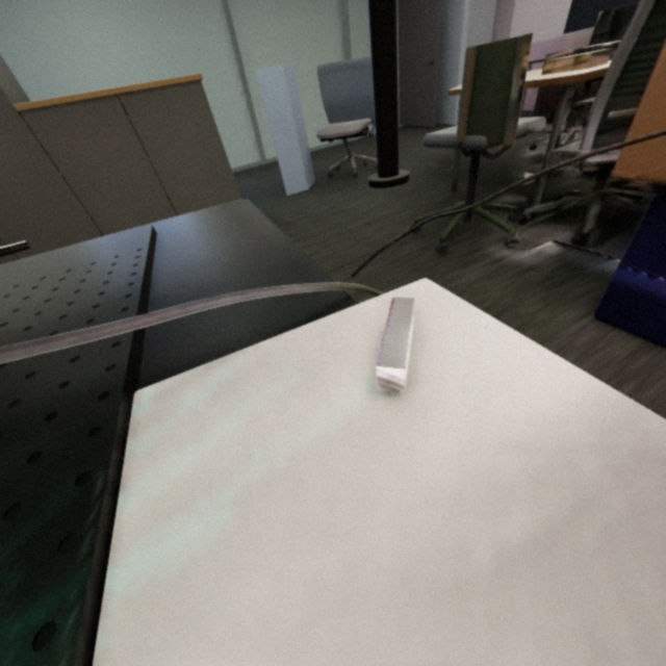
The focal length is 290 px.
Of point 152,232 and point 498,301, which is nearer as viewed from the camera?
point 152,232

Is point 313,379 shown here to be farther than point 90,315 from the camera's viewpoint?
No

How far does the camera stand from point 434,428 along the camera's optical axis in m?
0.120

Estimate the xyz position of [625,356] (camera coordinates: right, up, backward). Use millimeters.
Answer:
(976, -78, -958)

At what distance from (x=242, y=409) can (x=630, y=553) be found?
0.476 feet

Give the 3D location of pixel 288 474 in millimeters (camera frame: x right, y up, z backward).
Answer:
(-18, -56, -114)

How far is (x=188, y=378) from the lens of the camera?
0.545 feet

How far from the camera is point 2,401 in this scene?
0.168m

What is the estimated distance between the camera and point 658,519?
0.285 feet

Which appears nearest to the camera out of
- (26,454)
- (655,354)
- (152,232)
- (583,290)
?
(26,454)

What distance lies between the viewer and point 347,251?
194.0cm

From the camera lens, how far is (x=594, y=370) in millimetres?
935

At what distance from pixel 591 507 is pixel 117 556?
6.29 inches

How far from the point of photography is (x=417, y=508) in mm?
98

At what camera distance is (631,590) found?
0.251 ft

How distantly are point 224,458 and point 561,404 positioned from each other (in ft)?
0.473

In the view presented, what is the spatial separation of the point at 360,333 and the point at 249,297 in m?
0.068
